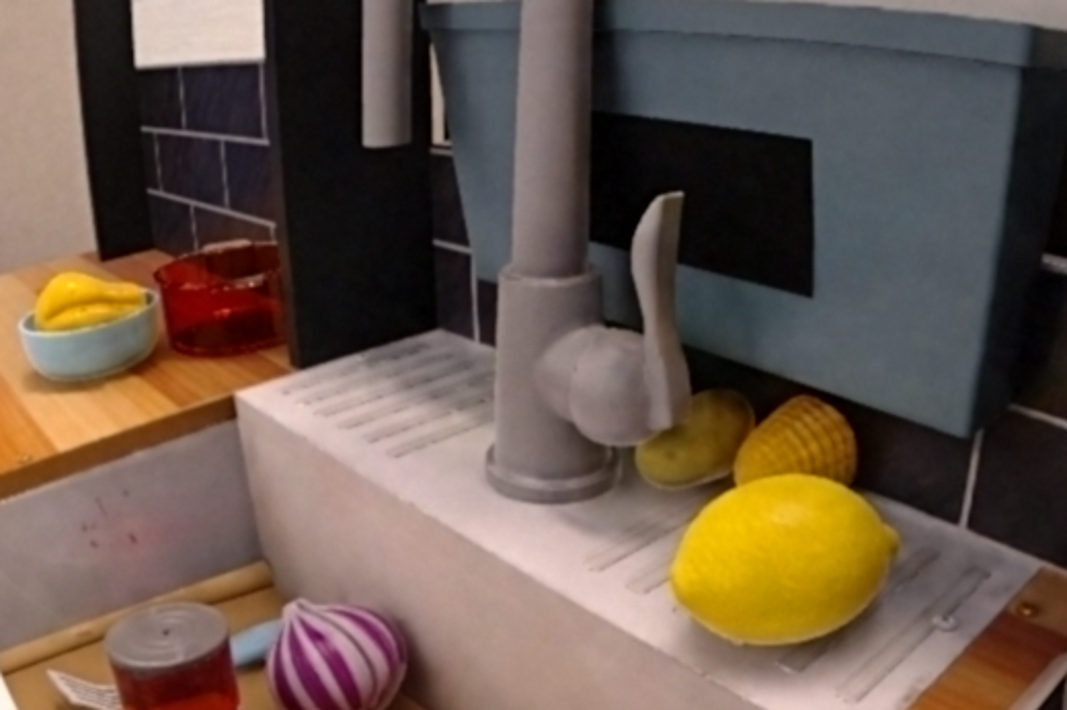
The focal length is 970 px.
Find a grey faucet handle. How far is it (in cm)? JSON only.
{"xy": [620, 372], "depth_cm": 29.0}
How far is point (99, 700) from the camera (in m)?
0.33
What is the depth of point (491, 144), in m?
0.35
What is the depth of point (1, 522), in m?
0.34
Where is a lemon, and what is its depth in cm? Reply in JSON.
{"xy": [768, 534], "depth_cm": 23.3}
